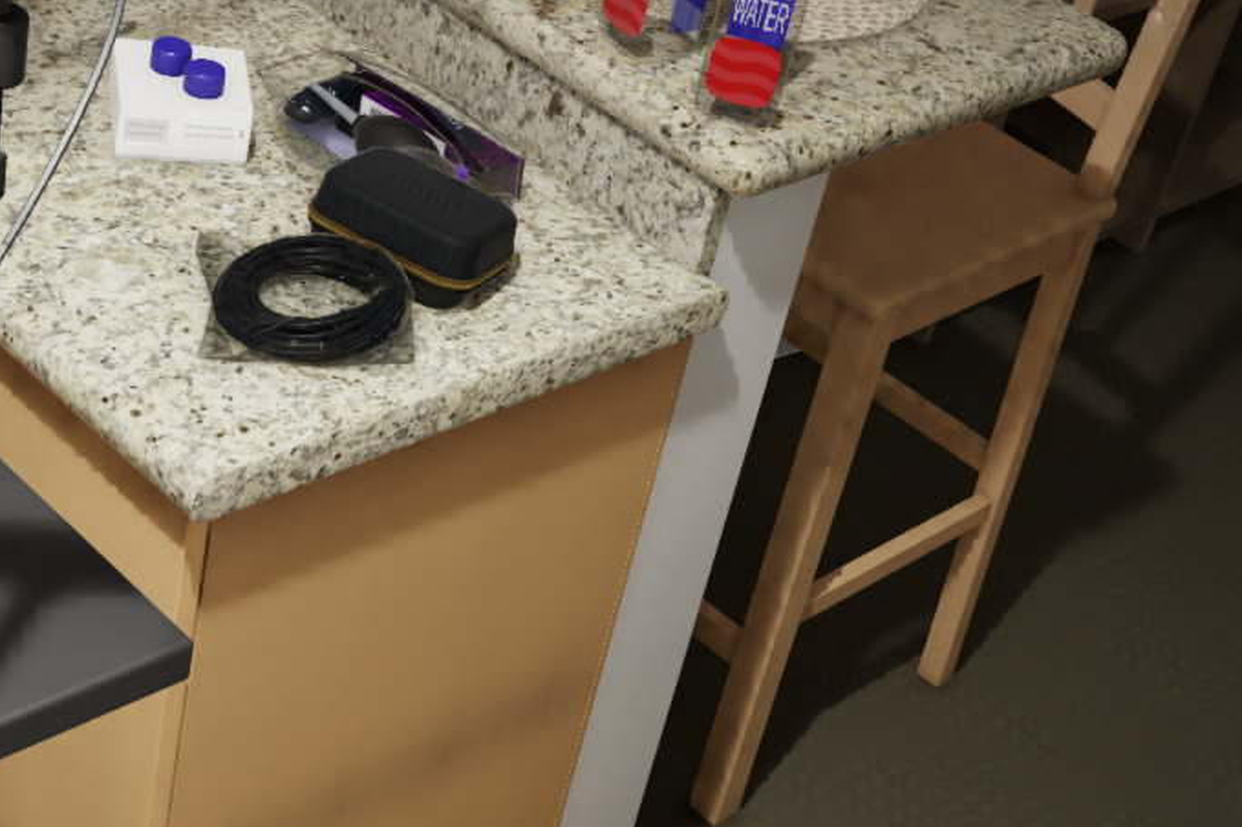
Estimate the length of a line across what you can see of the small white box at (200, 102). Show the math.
True size: about 11.0 cm
Edges: (109, 97), (252, 105)
Size in pixels = sqrt((252 - 109)^2 + (105 - 97)^2) = 143 px
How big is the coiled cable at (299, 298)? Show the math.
True size: about 13.7 cm
Edges: (208, 294), (411, 303)
Size in pixels = sqrt((411 - 208)^2 + (303 - 294)^2) = 203 px
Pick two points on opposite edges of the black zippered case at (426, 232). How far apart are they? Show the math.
True size: about 14.0 cm
Edges: (325, 172), (497, 275)
Size in pixels = sqrt((497 - 325)^2 + (275 - 172)^2) = 200 px
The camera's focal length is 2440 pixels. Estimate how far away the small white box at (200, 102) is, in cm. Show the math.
Depth = focal length * true size / size in pixels = 2440 * 11.0 / 143 = 187.7 cm
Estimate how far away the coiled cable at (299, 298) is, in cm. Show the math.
Depth = focal length * true size / size in pixels = 2440 * 13.7 / 203 = 164.7 cm
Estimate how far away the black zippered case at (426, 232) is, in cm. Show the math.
Depth = focal length * true size / size in pixels = 2440 * 14.0 / 200 = 170.8 cm
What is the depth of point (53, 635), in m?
1.268
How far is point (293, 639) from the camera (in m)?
1.722
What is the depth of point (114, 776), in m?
1.742
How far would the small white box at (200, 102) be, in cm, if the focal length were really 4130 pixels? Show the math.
Depth = focal length * true size / size in pixels = 4130 * 11.0 / 143 = 317.7 cm
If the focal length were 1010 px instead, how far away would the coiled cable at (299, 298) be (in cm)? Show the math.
Depth = focal length * true size / size in pixels = 1010 * 13.7 / 203 = 68.2 cm
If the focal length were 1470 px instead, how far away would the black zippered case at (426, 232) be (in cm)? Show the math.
Depth = focal length * true size / size in pixels = 1470 * 14.0 / 200 = 102.9 cm
